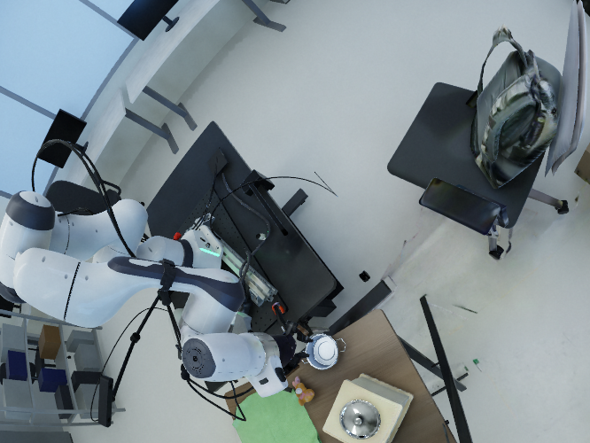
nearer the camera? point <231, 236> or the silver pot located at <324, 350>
the silver pot located at <324, 350>

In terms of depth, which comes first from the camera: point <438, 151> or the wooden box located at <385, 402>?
the wooden box located at <385, 402>

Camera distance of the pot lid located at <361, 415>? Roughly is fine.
23 inches

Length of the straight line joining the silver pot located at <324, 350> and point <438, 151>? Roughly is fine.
31 inches

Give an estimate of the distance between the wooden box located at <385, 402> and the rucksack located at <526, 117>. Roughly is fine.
29 inches

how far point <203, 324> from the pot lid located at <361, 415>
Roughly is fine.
16 inches

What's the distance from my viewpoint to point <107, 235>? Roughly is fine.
26 inches

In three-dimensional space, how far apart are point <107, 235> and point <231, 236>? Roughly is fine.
18 inches

